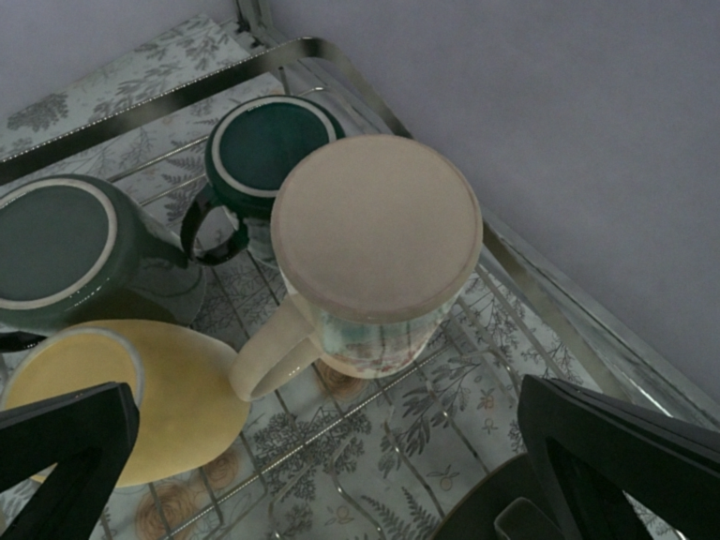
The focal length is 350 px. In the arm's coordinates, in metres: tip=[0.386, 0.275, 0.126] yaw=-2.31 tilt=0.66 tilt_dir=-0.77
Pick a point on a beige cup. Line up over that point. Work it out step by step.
Beige cup: at (357, 251)
Spot straight below the gripper: (345, 400)
Error right in the picture ≈ 0.006 m
Error up in the picture ≈ 0.047 m
Picture right, in the arm's axes = (cos(yaw), sin(yaw)) = (cos(-2.31), sin(-2.31)) = (-0.674, -0.739)
Picture up, in the arm's axes = (-sin(yaw), cos(yaw)) = (0.739, -0.674)
Move = error right × picture right + error up × picture up = 0.006 × (-0.674, -0.739) + 0.047 × (0.739, -0.674) = (0.031, -0.036) m
New position = tip + move = (0.386, 0.275) + (0.031, -0.036) = (0.417, 0.239) m
Length of the move = √(0.031² + (-0.036)²) = 0.048 m
Lined up before moving (within 0.02 m)? 0.048 ≥ 0.02, so no
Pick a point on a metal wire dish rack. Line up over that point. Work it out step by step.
Metal wire dish rack: at (171, 105)
Spot straight below the gripper: (345, 400)
Error right in the picture ≈ -0.108 m
Error up in the picture ≈ 0.168 m
Picture right, in the arm's axes = (cos(yaw), sin(yaw)) = (cos(-2.31), sin(-2.31)) = (-0.674, -0.739)
Picture up, in the arm's axes = (-sin(yaw), cos(yaw)) = (0.739, -0.674)
Move = error right × picture right + error up × picture up = -0.108 × (-0.674, -0.739) + 0.168 × (0.739, -0.674) = (0.197, -0.033) m
New position = tip + move = (0.386, 0.275) + (0.197, -0.033) = (0.583, 0.242) m
Length of the move = √(0.197² + (-0.033)²) = 0.200 m
Lined up before moving (within 0.02 m)? 0.200 ≥ 0.02, so no
